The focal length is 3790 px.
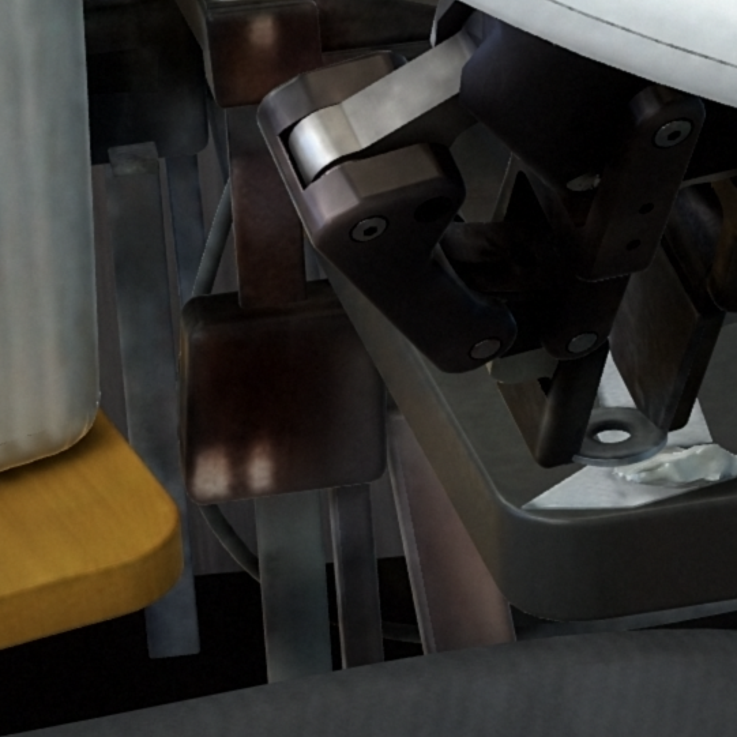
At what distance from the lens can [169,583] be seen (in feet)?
3.030

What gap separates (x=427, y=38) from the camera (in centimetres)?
93.2

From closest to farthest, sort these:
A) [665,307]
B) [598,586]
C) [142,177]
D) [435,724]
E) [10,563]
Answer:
[665,307] < [435,724] < [598,586] < [10,563] < [142,177]

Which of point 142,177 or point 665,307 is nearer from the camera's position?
point 665,307

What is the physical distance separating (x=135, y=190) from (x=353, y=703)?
522 mm

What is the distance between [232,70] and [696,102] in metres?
0.374

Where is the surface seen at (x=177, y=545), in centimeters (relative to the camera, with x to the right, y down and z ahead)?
(-4.7, 4.3, 92.6)

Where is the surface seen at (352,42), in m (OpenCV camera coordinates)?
(-0.004, -0.080, 0.929)

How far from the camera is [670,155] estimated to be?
0.566 metres

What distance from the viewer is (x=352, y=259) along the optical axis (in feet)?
1.847

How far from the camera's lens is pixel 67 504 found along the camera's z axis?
0.938 m

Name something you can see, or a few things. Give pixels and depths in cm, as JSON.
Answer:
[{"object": "washer", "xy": [643, 429], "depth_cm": 64.9}]

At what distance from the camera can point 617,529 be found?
0.777 m

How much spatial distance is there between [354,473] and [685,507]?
211mm

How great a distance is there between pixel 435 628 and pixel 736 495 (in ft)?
0.773

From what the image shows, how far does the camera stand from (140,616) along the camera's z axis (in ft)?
5.614

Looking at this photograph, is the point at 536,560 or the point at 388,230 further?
the point at 536,560

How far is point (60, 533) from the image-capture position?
0.924 metres
